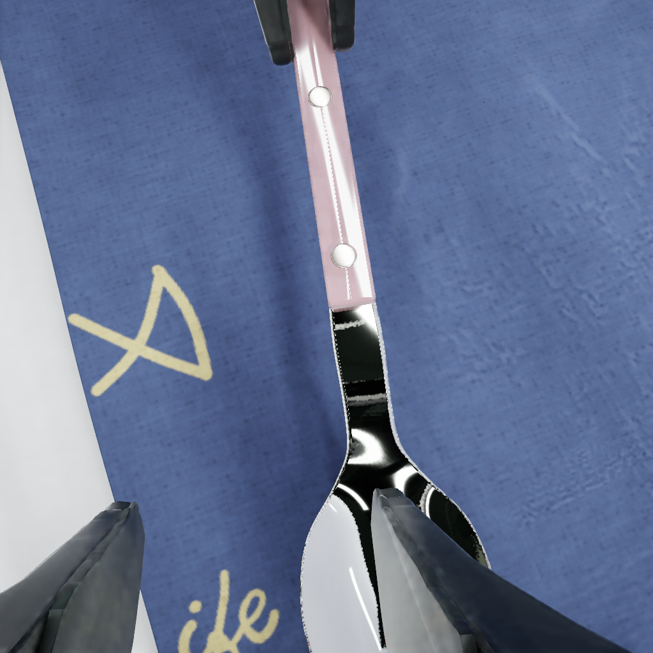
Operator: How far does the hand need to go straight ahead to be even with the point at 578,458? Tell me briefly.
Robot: 2.6 in or so.
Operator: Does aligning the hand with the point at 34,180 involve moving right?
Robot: No.
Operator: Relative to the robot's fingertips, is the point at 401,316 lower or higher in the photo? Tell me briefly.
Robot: In the photo, the point at 401,316 appears higher than the robot's fingertips.
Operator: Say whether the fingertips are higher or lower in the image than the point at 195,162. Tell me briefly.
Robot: In the image, the fingertips appear lower than the point at 195,162.
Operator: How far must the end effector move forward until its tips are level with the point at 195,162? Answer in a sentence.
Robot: The point at 195,162 is 7.0 in ahead.
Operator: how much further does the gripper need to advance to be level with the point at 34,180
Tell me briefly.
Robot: About 6.8 in.
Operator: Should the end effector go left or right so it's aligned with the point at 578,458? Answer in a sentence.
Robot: The answer is right.
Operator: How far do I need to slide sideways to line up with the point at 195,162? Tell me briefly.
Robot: Should be 1.1 in to the left.
